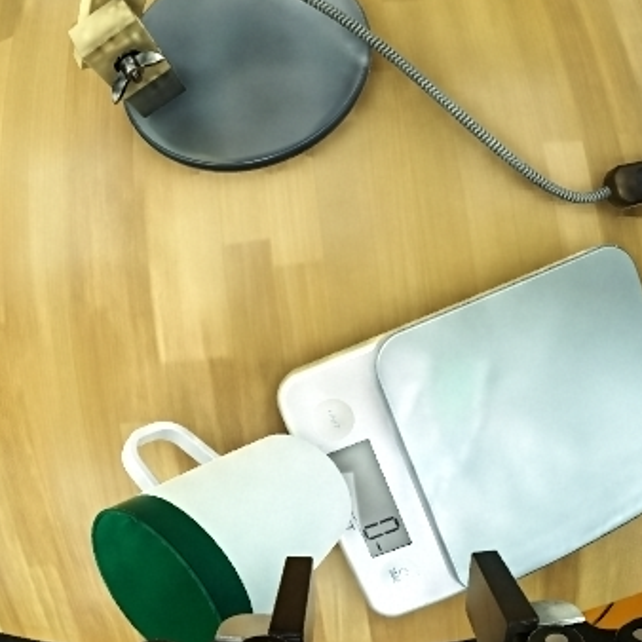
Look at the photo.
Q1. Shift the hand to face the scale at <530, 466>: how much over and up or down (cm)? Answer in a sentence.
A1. The sideways and vertical offset from the gripper's axis to the scale at <530, 466> is 8.0 cm right and 0.2 cm up.

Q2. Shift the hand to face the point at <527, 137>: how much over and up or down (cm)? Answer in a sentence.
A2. The sideways and vertical offset from the gripper's axis to the point at <527, 137> is 9.0 cm right and 17.9 cm up.

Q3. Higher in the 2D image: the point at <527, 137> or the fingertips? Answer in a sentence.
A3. The point at <527, 137> is higher in the 2D image.

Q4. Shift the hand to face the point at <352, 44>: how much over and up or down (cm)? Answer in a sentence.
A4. The sideways and vertical offset from the gripper's axis to the point at <352, 44> is 0.9 cm left and 22.8 cm up.

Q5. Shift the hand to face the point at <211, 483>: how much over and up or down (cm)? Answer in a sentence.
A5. The sideways and vertical offset from the gripper's axis to the point at <211, 483> is 6.4 cm left and 1.3 cm up.

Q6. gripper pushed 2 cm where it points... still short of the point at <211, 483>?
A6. Yes.

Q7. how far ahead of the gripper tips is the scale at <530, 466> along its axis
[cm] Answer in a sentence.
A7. Looking down the gripper's axis, the fingertips are behind the scale at <530, 466> by 10.1 cm.

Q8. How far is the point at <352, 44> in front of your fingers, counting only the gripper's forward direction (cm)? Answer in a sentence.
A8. The approach depth from the fingertips to the point at <352, 44> is about 11.9 cm.

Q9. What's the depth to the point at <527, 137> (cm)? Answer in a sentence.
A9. In this image, the depth of the point at <527, 137> is roughly 25.1 cm.

